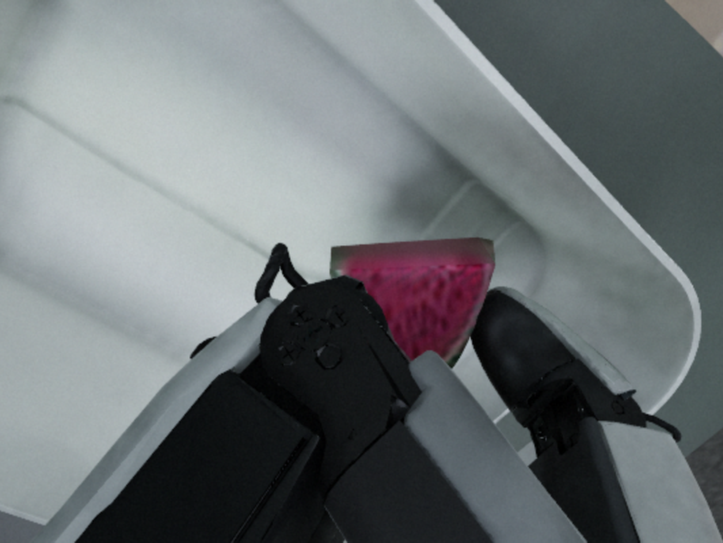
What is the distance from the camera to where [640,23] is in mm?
173

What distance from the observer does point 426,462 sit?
0.040 meters

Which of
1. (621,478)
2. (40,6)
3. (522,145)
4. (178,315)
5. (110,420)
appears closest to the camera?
(621,478)

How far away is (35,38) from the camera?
0.166 metres

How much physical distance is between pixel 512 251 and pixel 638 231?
4.02 inches

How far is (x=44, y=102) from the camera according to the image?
0.177 metres

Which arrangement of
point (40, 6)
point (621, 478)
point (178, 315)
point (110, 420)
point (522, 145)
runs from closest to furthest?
point (621, 478) → point (522, 145) → point (40, 6) → point (110, 420) → point (178, 315)

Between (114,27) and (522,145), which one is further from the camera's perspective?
(114,27)

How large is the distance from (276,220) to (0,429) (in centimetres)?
13.8

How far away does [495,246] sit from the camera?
0.698ft

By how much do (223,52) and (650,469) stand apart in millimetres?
205

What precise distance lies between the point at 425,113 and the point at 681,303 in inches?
4.50

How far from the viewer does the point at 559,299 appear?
0.654 feet

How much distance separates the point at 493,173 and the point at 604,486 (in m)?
0.119

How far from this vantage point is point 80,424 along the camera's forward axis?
0.586 ft

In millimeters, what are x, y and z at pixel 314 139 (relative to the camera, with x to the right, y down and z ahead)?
(-22, -63, 187)

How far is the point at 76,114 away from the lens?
17.9cm

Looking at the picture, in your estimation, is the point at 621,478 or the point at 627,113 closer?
the point at 621,478

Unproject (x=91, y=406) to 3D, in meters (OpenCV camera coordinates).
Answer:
(-0.123, 0.062, 0.186)

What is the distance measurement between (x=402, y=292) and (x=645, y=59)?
166 millimetres

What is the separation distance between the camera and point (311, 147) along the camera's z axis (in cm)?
18.8

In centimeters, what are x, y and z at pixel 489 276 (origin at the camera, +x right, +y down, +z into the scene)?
(4.4, 0.2, 13.3)

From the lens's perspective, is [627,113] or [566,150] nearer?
[566,150]
